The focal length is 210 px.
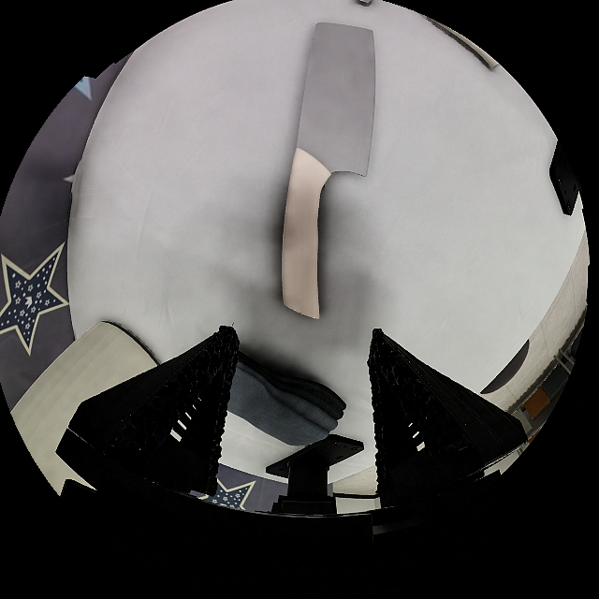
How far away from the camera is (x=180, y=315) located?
179 millimetres

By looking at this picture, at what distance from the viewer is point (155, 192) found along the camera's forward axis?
13.1cm

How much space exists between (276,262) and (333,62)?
0.160m

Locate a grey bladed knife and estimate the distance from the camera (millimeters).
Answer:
(333,113), 101 millimeters

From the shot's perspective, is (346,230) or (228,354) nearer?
(228,354)

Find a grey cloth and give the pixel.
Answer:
[257,390]

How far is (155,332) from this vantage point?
0.626 feet

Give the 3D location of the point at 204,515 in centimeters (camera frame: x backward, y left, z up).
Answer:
(-1.8, 1.5, -3.3)

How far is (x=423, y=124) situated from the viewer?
99 mm

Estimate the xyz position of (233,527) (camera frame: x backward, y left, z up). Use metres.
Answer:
(-0.017, 0.010, -0.034)

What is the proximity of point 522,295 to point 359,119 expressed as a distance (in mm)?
245

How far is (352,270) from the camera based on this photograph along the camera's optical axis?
152 millimetres

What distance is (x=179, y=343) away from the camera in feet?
0.634

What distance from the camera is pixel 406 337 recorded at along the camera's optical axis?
175 millimetres

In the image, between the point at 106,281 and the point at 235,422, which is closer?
the point at 106,281

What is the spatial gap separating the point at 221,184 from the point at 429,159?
0.497ft

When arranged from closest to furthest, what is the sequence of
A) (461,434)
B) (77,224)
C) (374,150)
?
(461,434)
(374,150)
(77,224)

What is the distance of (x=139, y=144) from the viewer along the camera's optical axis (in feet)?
0.365

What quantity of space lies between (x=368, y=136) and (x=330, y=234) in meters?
0.076
